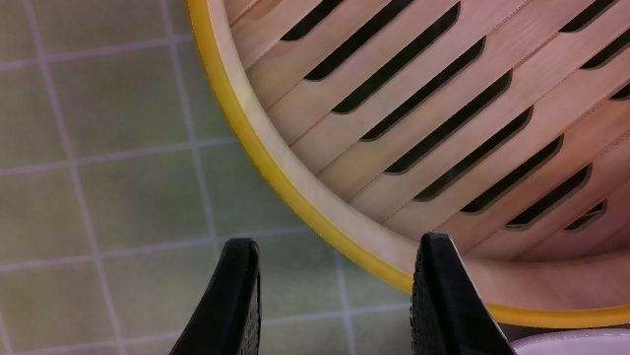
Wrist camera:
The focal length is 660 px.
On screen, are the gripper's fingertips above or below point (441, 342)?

Above

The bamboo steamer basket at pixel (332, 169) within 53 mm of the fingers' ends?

No

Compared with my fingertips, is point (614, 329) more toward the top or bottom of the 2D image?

Bottom

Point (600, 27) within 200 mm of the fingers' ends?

Yes

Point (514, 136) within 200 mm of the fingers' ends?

Yes

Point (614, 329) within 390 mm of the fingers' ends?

Yes

